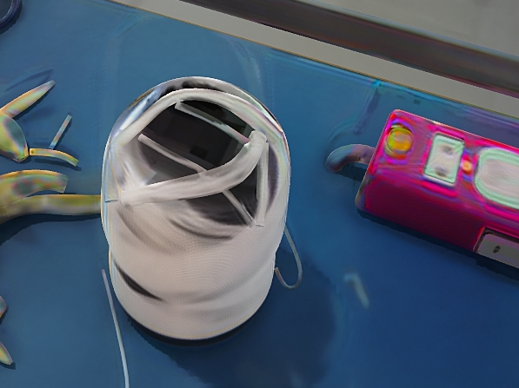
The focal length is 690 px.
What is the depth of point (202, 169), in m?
0.25
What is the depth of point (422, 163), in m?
0.34
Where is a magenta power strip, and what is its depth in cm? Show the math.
Location: (444, 187)
Endpoints: (436, 238), (471, 133)
Size in pixels = sqrt((471 - 436)^2 + (238 - 133)^2) = 111 px
True size: about 5.9 cm
Distance from the camera = focal length * true size / size in pixels = 690 * 5.9 / 111 = 36.7 cm
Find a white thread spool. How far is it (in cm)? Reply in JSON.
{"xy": [178, 282], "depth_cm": 26.2}
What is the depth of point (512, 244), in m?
0.33
